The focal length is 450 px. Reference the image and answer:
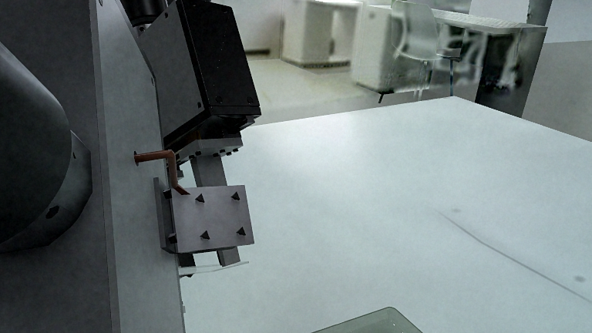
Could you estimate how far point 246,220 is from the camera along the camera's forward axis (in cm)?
19.7

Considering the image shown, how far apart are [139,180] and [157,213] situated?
21 millimetres

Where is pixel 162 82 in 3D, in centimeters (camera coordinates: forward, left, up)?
(30.8, 9.2, 5.8)

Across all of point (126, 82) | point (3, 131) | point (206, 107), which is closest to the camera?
point (3, 131)

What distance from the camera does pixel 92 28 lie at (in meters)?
0.13

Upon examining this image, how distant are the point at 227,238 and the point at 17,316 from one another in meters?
0.09

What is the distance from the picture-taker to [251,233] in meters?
0.20

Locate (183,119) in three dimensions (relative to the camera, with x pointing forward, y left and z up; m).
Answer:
(0.295, 0.074, 0.031)

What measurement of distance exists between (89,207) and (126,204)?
15mm

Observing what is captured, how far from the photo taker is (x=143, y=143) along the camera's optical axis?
0.538 feet

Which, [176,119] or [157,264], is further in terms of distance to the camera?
[176,119]

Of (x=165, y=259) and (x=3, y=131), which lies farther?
(x=165, y=259)

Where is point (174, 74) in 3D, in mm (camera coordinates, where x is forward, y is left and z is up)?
(297, 81, 61)

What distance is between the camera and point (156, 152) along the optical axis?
5.88 inches

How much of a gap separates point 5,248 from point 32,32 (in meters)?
0.06

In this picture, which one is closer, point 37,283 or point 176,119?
point 37,283

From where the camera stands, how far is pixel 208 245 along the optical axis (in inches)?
7.29

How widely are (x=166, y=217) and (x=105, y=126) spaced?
6.1cm

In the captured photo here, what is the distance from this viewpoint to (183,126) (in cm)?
29.6

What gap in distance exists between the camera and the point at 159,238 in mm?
162

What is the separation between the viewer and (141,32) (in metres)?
0.34

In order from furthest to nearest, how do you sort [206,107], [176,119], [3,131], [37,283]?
[176,119] → [206,107] → [37,283] → [3,131]

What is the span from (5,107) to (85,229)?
0.155 feet
